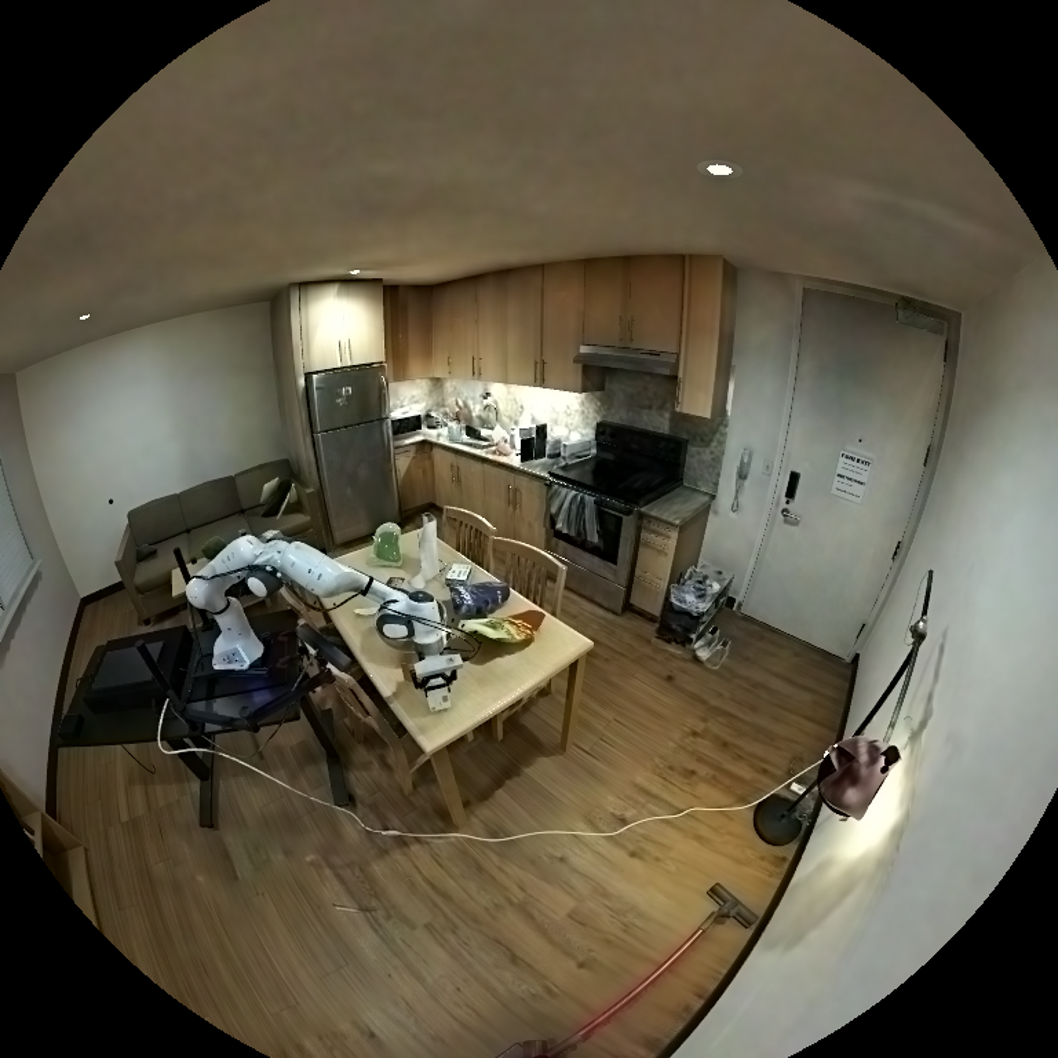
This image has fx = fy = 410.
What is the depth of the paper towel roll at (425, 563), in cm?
187.1
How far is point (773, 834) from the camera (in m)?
1.25
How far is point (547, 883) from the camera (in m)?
1.20
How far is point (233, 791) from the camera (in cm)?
136.0
